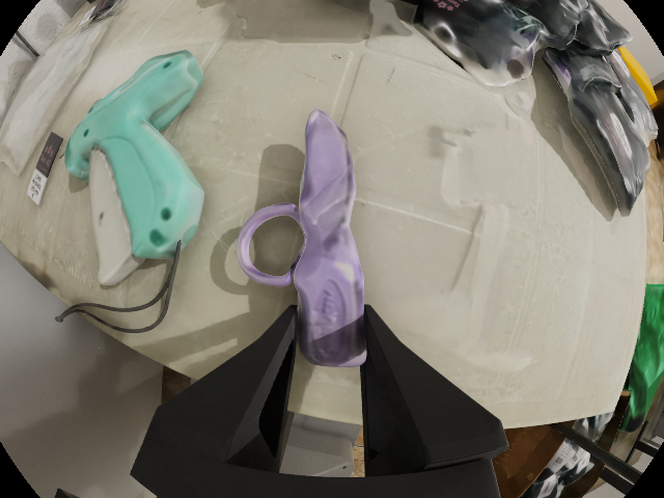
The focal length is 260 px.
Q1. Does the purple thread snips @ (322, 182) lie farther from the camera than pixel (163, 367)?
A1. No.

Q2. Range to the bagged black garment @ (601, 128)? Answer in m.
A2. Looking through the camera, the bagged black garment @ (601, 128) is about 0.106 meters away.

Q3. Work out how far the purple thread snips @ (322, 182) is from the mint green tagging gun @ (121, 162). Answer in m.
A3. The real-world distance between the purple thread snips @ (322, 182) and the mint green tagging gun @ (121, 162) is approximately 0.109 meters.

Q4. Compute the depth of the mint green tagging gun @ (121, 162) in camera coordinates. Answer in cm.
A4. The mint green tagging gun @ (121, 162) lies at roughly 10.4 centimeters from the camera.

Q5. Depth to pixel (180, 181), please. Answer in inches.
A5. The camera sees pixel (180, 181) at a depth of 4.2 inches.

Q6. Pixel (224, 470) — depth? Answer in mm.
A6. The range from the camera to pixel (224, 470) is 32 millimeters.

